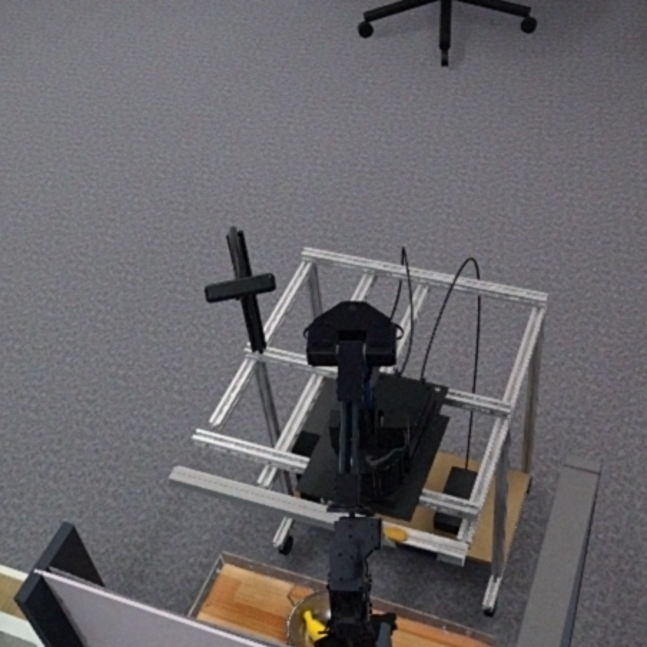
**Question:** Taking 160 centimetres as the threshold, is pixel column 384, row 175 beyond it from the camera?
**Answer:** yes

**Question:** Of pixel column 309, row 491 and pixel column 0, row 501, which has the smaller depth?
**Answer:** pixel column 309, row 491

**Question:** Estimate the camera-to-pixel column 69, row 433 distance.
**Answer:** 234 centimetres

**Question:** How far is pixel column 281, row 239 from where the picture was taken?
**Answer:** 276 centimetres

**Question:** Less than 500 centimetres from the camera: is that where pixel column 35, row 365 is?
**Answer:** yes

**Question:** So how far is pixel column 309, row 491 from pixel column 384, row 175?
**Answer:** 167 centimetres

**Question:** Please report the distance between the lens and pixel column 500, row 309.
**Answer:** 248 centimetres

